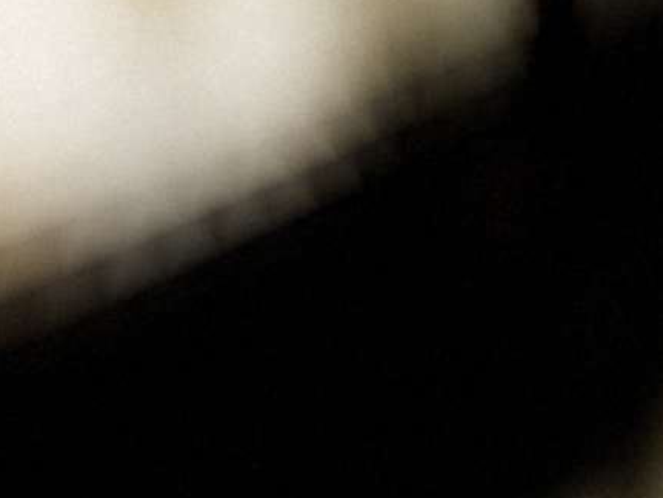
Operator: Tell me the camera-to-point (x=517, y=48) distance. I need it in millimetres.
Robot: About 726 mm
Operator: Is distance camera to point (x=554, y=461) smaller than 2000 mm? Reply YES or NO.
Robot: YES
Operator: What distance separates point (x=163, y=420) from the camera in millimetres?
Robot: About 594 mm
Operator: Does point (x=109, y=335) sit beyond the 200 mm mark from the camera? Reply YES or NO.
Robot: YES
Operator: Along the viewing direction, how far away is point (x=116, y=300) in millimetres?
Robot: About 553 mm
